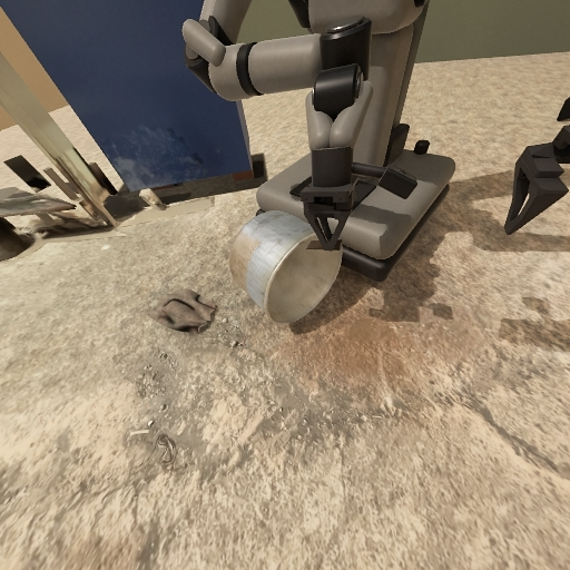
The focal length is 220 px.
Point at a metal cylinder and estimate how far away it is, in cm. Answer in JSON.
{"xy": [272, 254], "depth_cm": 45.3}
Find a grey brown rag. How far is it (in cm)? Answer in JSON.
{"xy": [183, 310], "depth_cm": 64.5}
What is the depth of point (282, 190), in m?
0.674
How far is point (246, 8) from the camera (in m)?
0.410
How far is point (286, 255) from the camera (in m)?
0.429
